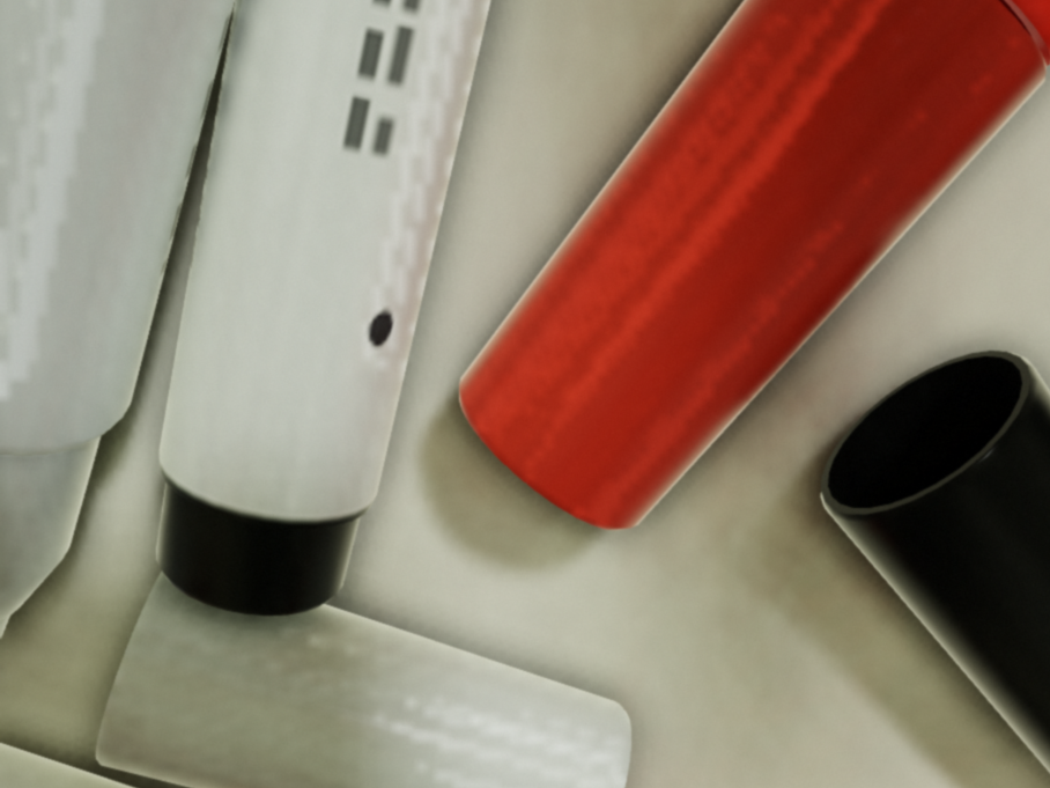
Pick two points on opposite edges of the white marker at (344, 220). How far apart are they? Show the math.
Physical size ≈ 1.4 cm
Endpoints: (203, 188), (434, 241)
Size in the image = √((434 - 203)² + (241 - 188)²) = 237 px
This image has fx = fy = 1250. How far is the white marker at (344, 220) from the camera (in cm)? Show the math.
Distance from the camera = focal length × physical size / size in the image = 1250 × 1.4 / 237 = 7.4 cm
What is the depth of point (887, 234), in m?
0.076
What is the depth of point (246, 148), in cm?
7.4
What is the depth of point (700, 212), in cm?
7.3
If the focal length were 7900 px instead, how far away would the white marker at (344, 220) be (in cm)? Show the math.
Distance from the camera = focal length × physical size / size in the image = 7900 × 1.4 / 237 = 46.7 cm
